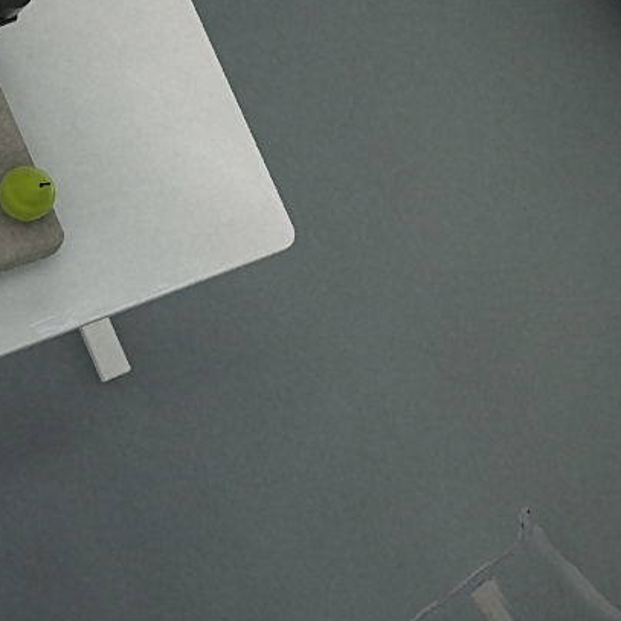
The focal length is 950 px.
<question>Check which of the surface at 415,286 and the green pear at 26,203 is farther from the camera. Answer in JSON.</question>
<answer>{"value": "surface at 415,286"}</answer>
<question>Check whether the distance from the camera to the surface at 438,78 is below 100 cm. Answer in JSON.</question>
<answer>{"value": false}</answer>
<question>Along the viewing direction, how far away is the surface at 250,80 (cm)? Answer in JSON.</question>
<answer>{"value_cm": 248}</answer>
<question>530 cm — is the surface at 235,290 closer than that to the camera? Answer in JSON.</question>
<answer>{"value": true}</answer>
